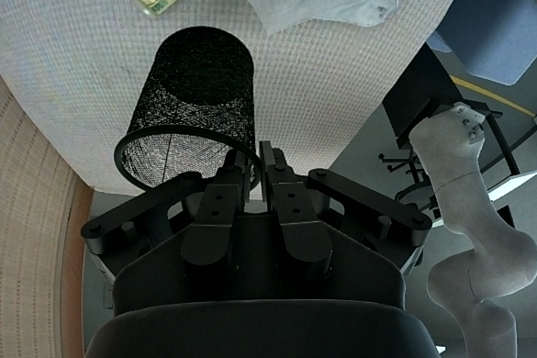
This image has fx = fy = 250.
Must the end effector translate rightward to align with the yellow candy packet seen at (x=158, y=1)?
No
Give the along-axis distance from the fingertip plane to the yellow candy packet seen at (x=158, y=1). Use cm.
13.8cm
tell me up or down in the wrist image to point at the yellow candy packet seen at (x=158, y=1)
Up
